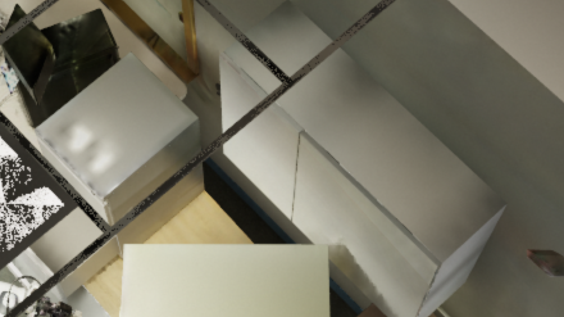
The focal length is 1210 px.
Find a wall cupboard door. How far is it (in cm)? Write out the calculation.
Location: (398, 275)
Edges: (296, 171), (424, 300)
Size in the image = √((424 − 296)² + (300 − 171)²) = 182 px
Real size ≈ 61.2 cm
Distance = focal length × real size ÷ size in the image = 1210 × 61.2 ÷ 182 = 406.9 cm
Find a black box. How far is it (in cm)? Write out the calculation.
Location: (27, 44)
Edges: (18, 74), (53, 50)
Size in the image = √((53 − 18)² + (74 − 50)²) = 42 px
Real size ≈ 18.1 cm
Distance = focal length × real size ÷ size in the image = 1210 × 18.1 ÷ 42 = 521.5 cm
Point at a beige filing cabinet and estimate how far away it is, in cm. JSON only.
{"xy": [192, 306], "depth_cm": 408.6}
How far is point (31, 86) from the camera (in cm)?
481.6
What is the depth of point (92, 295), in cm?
491.4
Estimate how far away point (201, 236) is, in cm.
500.1
